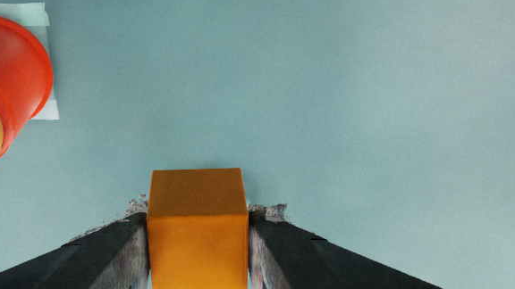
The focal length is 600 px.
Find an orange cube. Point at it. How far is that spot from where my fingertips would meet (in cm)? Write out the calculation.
Where the fingertips would meet: at (198, 233), depth ≈ 16.2 cm
Orange cube: at (192, 229), depth ≈ 14.6 cm
Ahead = object depth - fingertip depth = 14.6 - 16.2 = -1.6 cm
Right of the fingertips ≈ -0.1 cm
Down from the fingertips ≈ -0.2 cm
Straight-line distance = sqrt(ahead^2 + right^2 + down^2) = sqrt((-1.6)^2 + (-0.1)^2 + (-0.2)^2) = 1.6 cm
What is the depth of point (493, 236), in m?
0.39
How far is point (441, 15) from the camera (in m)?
0.32
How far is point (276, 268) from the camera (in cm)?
11.5
